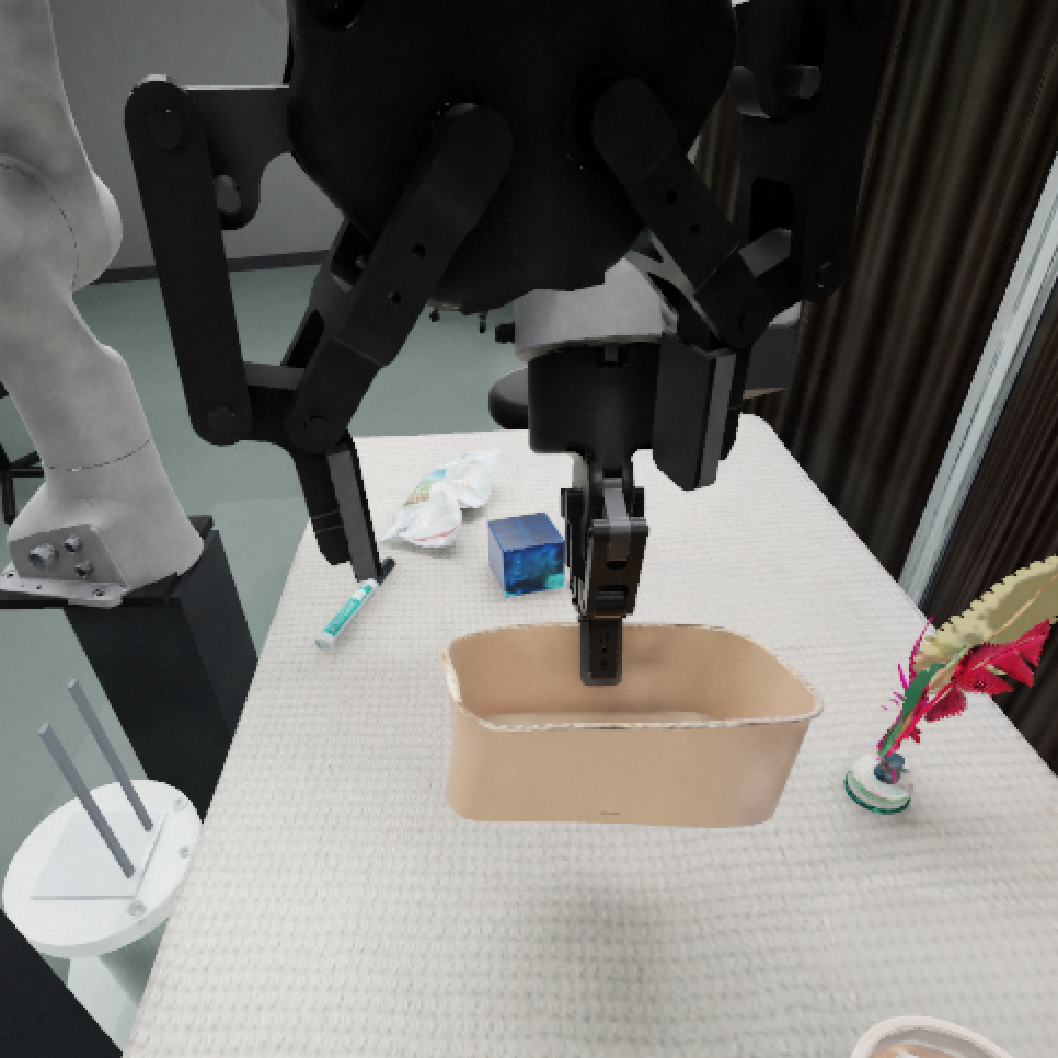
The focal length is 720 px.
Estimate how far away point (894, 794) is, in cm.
48.1
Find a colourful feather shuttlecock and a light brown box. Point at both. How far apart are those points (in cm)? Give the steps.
Colourful feather shuttlecock: at (1021, 607), depth ≈ 41.6 cm
Light brown box: at (671, 706), depth ≈ 40.8 cm
Gap in the image plane ≈ 21.3 cm
Depth gap = 41.6 − 40.8 = 0.8 cm
Straight-line distance = √(gap in the image plane² + depth gap²) = √(21.3² + 0.8²) = 21.3 cm
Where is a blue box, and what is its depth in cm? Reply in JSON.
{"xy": [529, 546], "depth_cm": 69.0}
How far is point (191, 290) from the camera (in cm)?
12.8
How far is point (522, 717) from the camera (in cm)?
41.2
